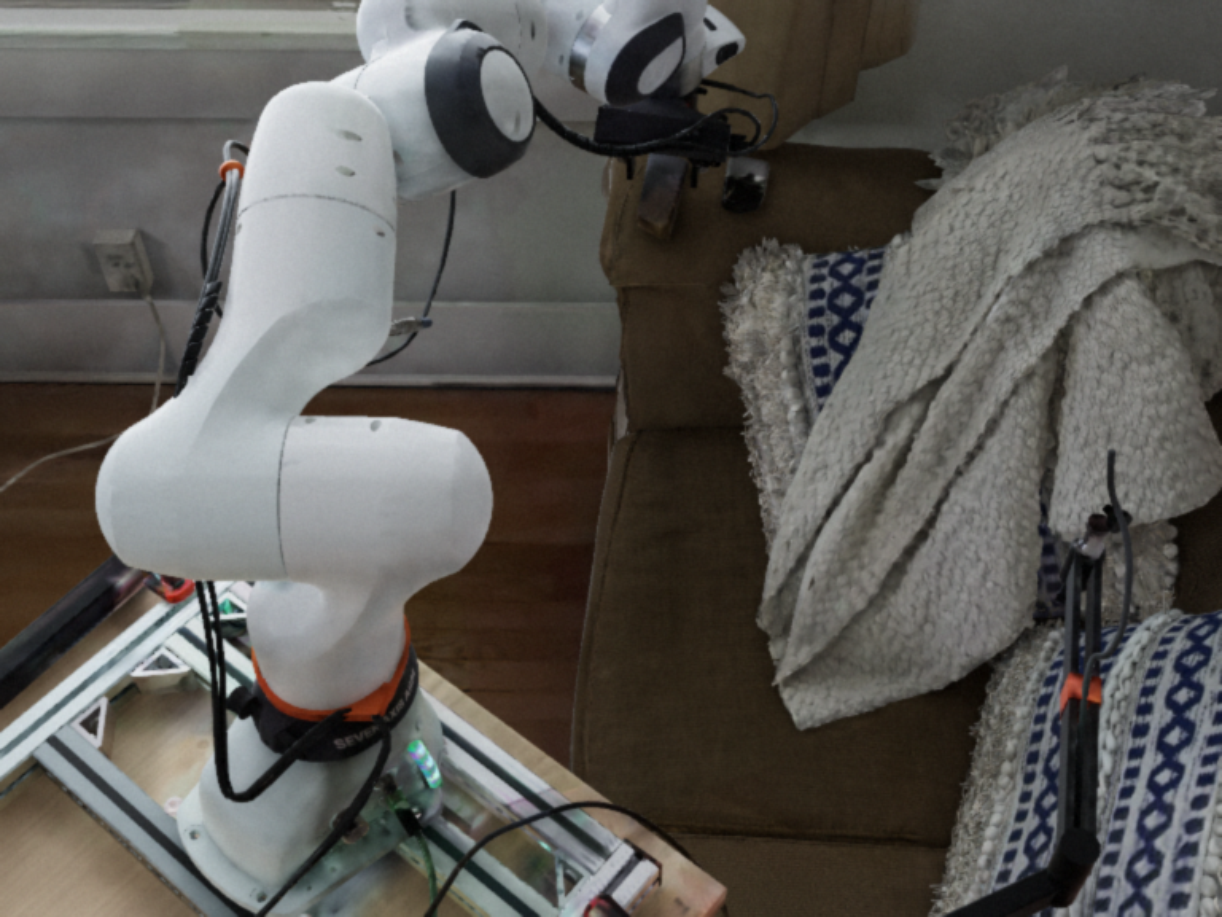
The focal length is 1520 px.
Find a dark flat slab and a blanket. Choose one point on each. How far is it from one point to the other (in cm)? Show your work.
Dark flat slab: pixel (661, 180), depth ≈ 177.6 cm
Blanket: pixel (883, 516), depth ≈ 160.2 cm
Gap across the image ≈ 44.9 cm
Depth gap = 177.6 − 160.2 = 17.4 cm
Total distance = √(gap across the image² + depth gap²) = √(44.9² + 17.4²) = 48.2 cm
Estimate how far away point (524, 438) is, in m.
2.490
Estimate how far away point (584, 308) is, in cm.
242.3
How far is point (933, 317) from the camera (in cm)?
156.3
